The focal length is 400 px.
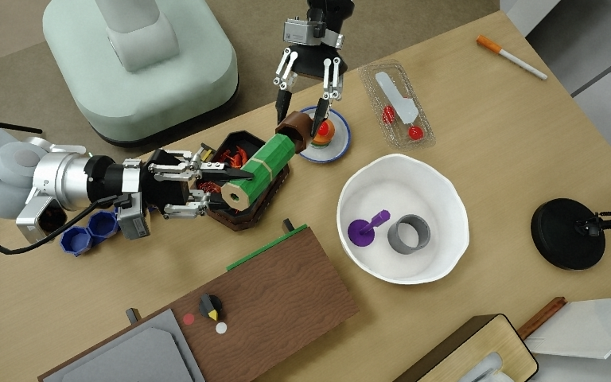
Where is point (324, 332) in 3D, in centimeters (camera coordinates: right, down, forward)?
(2.7, 20.7, 58.0)

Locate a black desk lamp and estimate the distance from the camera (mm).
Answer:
[569, 231], 773 mm

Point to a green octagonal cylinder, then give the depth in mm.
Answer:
(261, 161), 500 mm

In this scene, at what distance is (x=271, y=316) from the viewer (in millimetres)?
578

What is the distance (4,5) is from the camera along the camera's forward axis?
165.8 cm

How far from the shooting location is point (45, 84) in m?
1.564

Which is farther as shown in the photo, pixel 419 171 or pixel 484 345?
pixel 419 171

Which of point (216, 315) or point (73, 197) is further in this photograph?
point (216, 315)

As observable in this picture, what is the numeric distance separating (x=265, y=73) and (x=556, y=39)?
1.148 meters

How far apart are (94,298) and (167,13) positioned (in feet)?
3.718

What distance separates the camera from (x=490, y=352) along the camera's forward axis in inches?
24.96

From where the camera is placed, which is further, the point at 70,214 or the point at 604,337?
the point at 70,214

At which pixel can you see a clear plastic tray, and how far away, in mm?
[395,105], 806 mm

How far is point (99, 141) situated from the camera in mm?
1515

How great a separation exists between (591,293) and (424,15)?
5.122 feet

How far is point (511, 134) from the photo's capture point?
870 mm

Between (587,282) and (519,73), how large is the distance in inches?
19.00

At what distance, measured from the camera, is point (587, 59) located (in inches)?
51.90

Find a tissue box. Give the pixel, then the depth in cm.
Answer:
(470, 331), 65.6 cm

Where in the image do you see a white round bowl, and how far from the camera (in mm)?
[445, 216], 740 mm

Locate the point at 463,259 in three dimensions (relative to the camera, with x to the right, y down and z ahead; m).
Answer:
(0.304, 0.133, 0.762)

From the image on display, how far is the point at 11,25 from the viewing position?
1.632 metres
